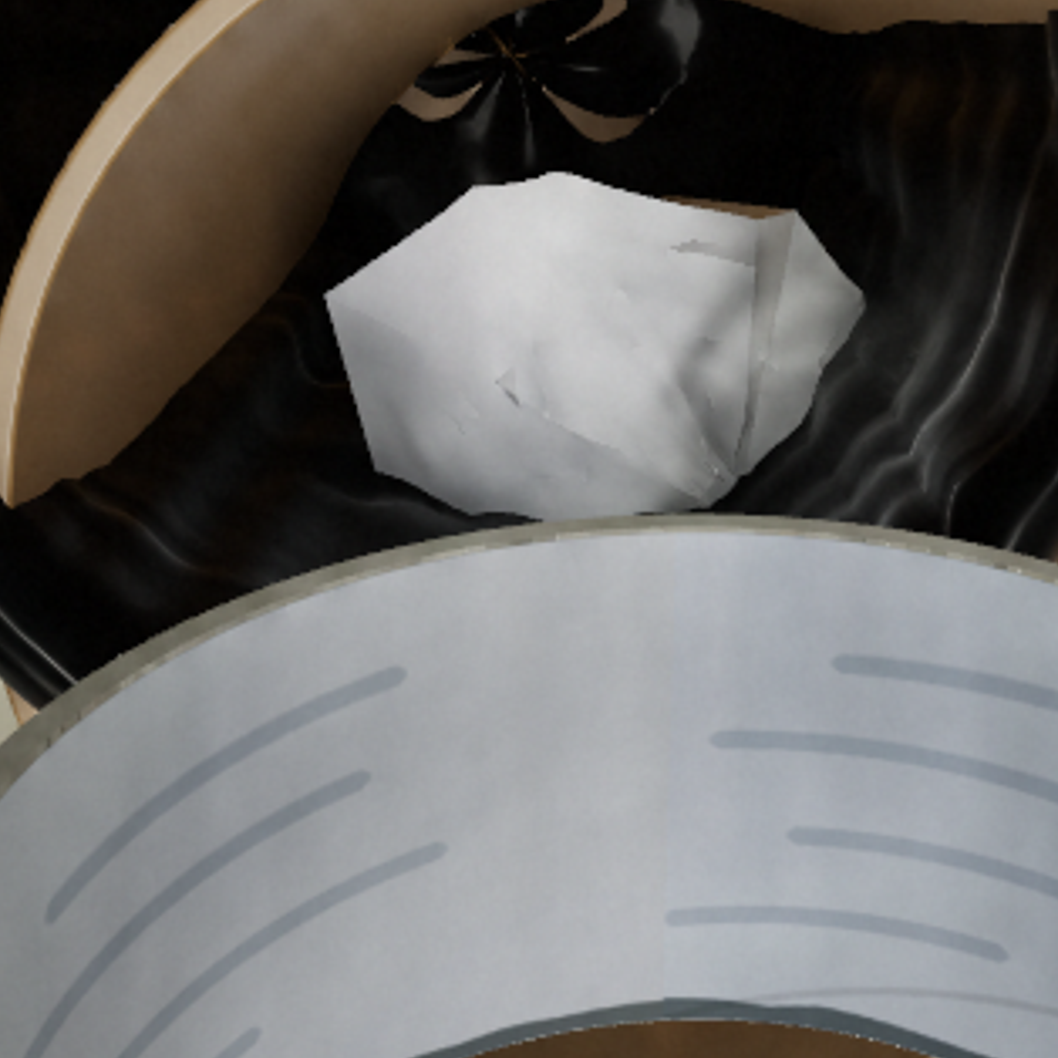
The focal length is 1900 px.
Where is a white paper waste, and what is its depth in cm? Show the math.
Position in the image: (692, 372)
Opposite edges: (344, 359), (852, 329)
Size in pixels = sqrt((852 - 344)**2 + (359 - 329)**2) = 509 px
True size ~ 11.7 cm
Distance from the camera = focal length * true size / size in pixels = 1900 * 11.7 / 509 = 43.7 cm
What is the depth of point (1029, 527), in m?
0.342
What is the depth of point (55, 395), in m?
0.347
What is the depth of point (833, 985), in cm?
14.4
